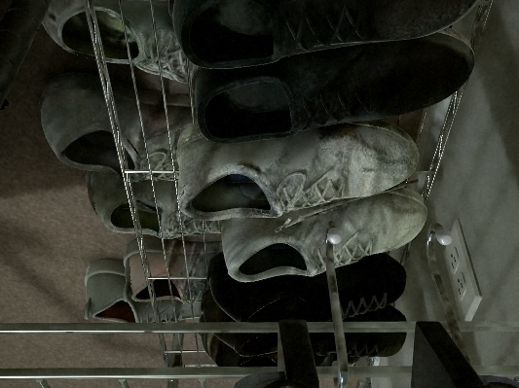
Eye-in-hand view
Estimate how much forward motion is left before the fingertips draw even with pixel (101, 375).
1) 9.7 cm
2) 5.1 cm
2) 5.1 cm
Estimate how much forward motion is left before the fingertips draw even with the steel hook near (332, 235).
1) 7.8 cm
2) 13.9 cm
1) 7.8 cm
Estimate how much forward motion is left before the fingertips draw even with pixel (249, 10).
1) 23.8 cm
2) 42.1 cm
2) 42.1 cm
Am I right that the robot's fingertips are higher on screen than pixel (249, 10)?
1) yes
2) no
2) no
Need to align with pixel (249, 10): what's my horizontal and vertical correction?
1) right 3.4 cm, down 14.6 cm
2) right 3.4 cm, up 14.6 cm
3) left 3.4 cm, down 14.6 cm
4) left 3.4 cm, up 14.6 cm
4) left 3.4 cm, up 14.6 cm
